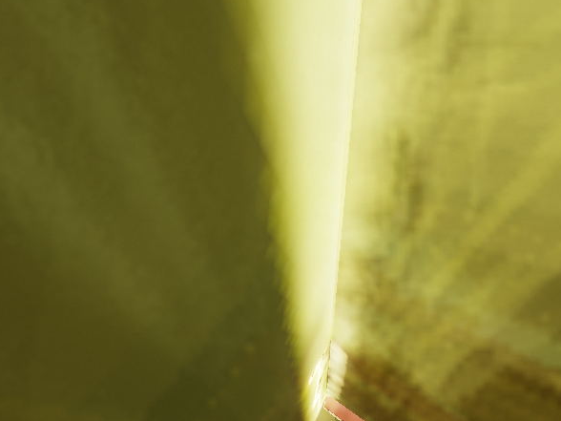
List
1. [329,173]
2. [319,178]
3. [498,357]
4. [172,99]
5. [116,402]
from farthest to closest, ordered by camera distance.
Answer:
[498,357] → [329,173] → [319,178] → [116,402] → [172,99]

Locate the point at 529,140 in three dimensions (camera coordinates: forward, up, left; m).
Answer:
(0.226, 0.062, -0.220)

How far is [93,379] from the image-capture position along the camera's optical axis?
13.5cm

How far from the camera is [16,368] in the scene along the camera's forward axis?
105 millimetres

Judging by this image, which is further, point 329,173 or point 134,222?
point 329,173

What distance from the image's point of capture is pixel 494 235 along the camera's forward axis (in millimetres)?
291

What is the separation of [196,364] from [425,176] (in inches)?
11.98

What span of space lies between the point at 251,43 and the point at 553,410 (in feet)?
2.19

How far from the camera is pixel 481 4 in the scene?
0.20m

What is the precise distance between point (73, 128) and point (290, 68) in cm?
14.5

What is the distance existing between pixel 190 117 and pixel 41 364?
0.13 metres

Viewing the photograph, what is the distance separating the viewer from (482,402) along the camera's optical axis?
49.4cm

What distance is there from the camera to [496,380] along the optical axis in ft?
1.42

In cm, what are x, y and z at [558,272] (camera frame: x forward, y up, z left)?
(27.4, -6.8, -30.4)

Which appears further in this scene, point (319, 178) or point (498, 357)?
point (498, 357)

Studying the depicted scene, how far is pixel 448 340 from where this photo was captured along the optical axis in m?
0.44

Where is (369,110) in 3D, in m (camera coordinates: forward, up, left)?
(0.291, 0.113, -0.101)

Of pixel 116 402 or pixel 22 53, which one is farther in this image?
pixel 116 402

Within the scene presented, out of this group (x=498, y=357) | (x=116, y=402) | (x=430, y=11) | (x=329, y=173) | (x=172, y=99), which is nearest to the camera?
(x=172, y=99)

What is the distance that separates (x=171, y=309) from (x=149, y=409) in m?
0.08

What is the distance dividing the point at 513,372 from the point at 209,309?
0.51 metres

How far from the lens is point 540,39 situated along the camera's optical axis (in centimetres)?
18.9

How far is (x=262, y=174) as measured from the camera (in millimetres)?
203
